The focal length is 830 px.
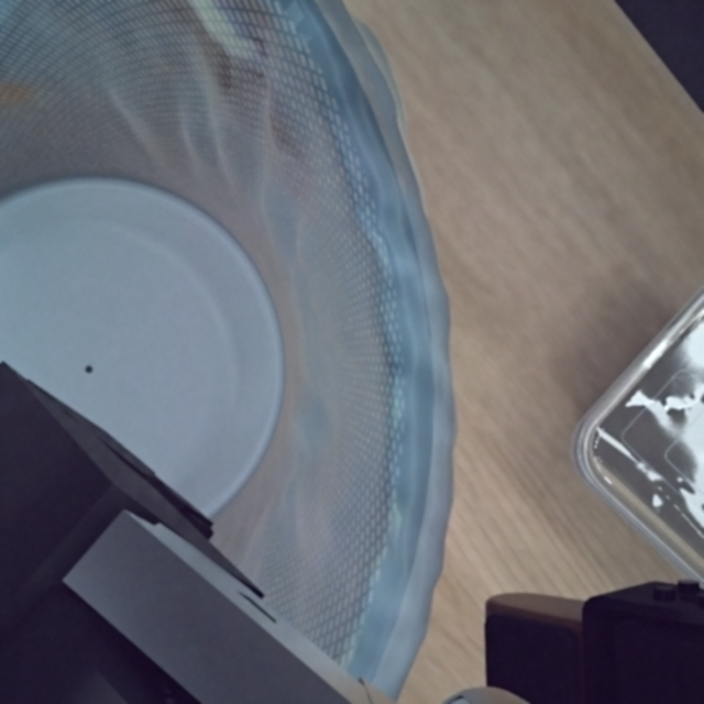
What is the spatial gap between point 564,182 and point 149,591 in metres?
0.395

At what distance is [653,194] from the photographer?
0.415 metres

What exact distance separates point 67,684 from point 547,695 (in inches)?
4.93

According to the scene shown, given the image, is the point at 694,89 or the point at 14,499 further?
the point at 694,89

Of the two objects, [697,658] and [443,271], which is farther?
[443,271]

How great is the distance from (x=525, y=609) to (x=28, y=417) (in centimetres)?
11.4

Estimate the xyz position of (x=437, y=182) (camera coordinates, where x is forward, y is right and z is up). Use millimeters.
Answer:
(409, 42, 84)

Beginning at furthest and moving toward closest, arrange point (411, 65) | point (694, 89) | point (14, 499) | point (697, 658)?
point (694, 89)
point (411, 65)
point (697, 658)
point (14, 499)

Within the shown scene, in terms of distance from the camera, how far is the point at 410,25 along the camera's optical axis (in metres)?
0.407

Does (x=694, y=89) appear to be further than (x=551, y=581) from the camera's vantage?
Yes

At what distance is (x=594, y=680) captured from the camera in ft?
0.494

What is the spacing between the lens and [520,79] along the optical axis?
41.0 centimetres

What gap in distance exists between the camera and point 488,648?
0.166m

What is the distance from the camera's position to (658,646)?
0.140m

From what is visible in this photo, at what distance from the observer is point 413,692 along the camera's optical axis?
0.411 metres

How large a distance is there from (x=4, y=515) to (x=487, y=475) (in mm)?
358

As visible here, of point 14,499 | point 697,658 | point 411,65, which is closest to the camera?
point 14,499

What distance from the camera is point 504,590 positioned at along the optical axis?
0.413 m

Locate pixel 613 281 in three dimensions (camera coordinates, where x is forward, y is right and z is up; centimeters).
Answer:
(41.4, 13.0, 3.5)

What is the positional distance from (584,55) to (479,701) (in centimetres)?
39.7

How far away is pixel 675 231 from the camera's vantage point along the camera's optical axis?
416 millimetres

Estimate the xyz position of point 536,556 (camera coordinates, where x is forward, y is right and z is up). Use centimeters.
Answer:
(41.4, 9.2, -10.2)

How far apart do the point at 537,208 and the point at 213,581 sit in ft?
1.258
